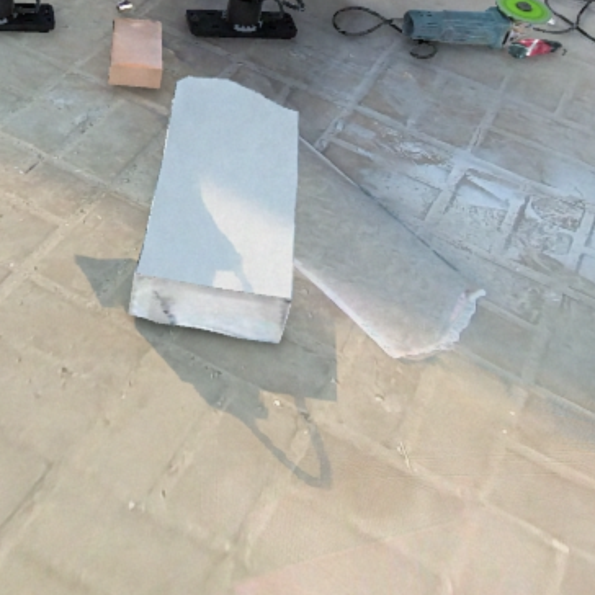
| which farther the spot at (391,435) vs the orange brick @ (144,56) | The orange brick @ (144,56) |
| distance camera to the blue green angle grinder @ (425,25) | 1.87 m |
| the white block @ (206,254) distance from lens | 1.28 m |
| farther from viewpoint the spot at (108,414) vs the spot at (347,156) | The spot at (347,156) |
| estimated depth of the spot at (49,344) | 1.24 m |
